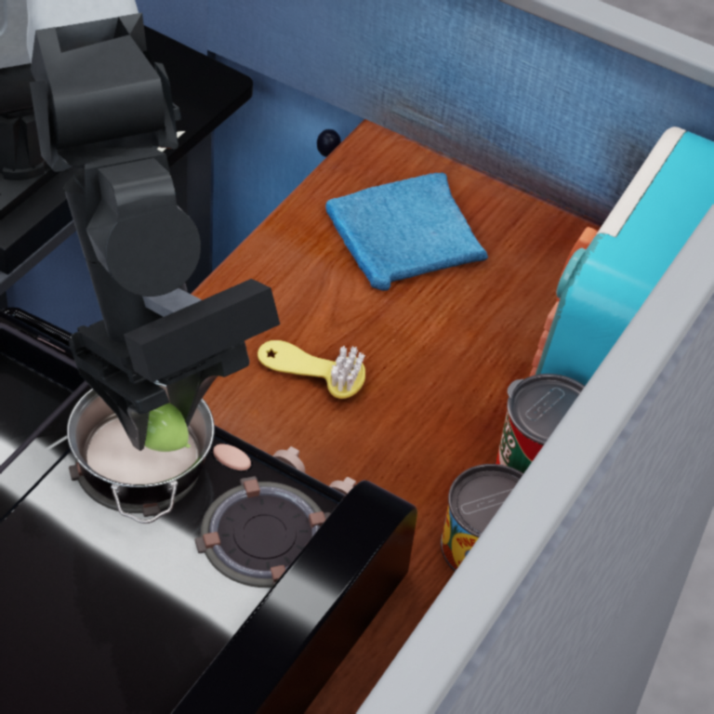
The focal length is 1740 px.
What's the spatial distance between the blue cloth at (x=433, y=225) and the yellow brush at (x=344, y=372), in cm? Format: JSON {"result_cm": 20.3}
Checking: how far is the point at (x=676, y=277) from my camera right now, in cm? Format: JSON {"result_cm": 106.1}
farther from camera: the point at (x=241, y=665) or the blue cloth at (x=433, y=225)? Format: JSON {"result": "blue cloth at (x=433, y=225)"}
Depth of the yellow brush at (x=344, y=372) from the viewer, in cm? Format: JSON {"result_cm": 133.6}
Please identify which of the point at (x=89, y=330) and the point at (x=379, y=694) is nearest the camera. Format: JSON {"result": "point at (x=379, y=694)"}
